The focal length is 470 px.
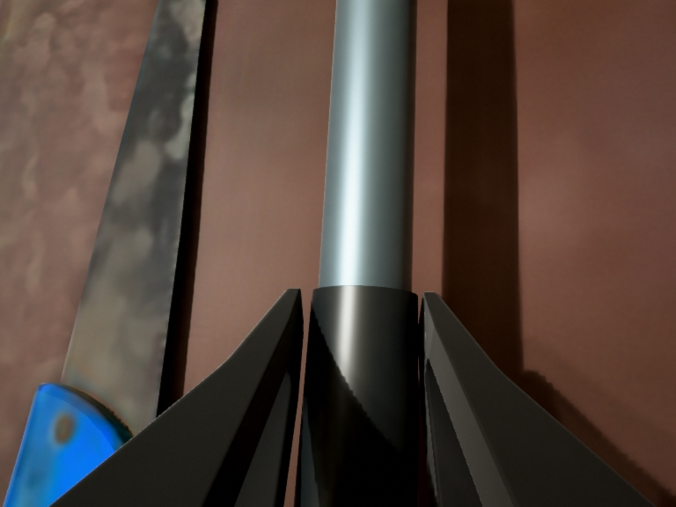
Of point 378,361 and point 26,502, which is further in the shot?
point 26,502

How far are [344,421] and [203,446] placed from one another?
3.9 centimetres

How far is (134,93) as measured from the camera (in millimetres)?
196

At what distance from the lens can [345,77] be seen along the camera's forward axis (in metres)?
0.112

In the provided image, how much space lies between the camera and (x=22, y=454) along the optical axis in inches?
6.06

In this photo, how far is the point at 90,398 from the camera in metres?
0.162

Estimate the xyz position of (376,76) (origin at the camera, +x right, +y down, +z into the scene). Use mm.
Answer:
(9, -41, 109)

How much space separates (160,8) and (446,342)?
200 millimetres

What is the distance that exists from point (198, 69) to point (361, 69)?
0.112 m

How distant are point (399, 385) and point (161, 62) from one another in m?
0.172

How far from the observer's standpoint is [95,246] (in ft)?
0.588

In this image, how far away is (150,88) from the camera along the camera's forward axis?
0.195 metres

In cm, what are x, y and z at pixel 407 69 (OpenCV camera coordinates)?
(1.7, -4.4, 11.3)

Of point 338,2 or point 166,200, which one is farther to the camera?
point 166,200

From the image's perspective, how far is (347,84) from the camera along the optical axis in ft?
0.365

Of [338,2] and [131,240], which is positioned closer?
[338,2]

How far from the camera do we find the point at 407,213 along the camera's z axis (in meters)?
0.107
